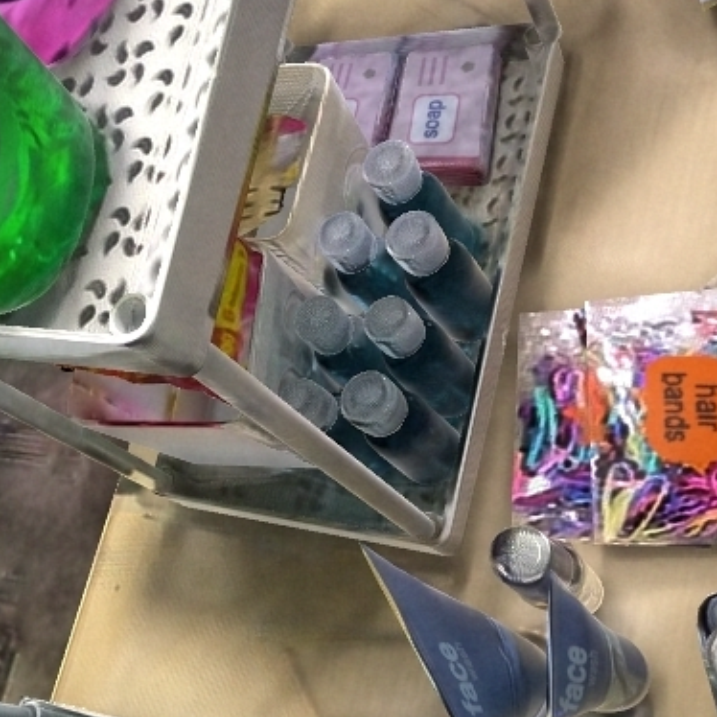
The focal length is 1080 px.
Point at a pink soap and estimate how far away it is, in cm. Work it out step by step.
Location: (438, 123)
Edges: (396, 107), (498, 117)
Span in pixels = √((498 − 396)² + (117 − 107)²) = 102 px
Actual span ≈ 5.4 cm
Depth = focal length × actual span / span in pixels = 1080 × 5.4 / 102 = 57.2 cm
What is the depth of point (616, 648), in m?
0.417
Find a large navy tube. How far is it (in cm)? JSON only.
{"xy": [501, 704], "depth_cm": 39.3}
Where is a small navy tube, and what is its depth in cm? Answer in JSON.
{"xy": [604, 673], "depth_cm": 40.4}
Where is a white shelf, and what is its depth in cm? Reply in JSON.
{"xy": [177, 35], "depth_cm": 35.4}
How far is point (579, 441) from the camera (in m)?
0.492
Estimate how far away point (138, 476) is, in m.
0.549
